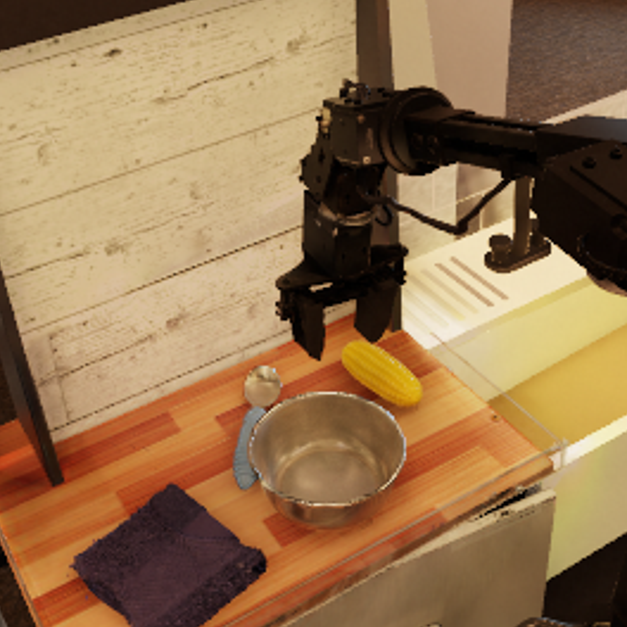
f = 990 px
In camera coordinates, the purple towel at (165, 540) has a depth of 0.732 m.
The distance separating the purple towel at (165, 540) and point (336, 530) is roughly 0.125 m.
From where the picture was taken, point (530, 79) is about 2.480 m away.
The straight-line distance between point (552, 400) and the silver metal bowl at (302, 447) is 0.299 m.
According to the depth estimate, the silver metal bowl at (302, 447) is 0.806 m from the camera.
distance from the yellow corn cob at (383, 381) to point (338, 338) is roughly 0.098 m
